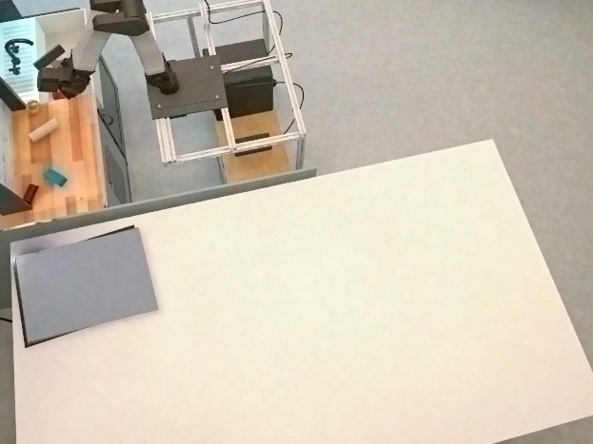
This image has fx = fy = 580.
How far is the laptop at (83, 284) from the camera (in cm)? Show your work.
Real span: about 30.9 cm
Edge pixels: (18, 303), (148, 267)
Span in pixels = sqrt((148 - 18)^2 + (303 - 267)^2) = 135 px
Depth = focal length * real span / span in pixels = 580 * 30.9 / 135 = 132.8 cm
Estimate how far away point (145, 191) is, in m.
2.265
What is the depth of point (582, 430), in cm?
193.8
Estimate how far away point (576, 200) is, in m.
2.294
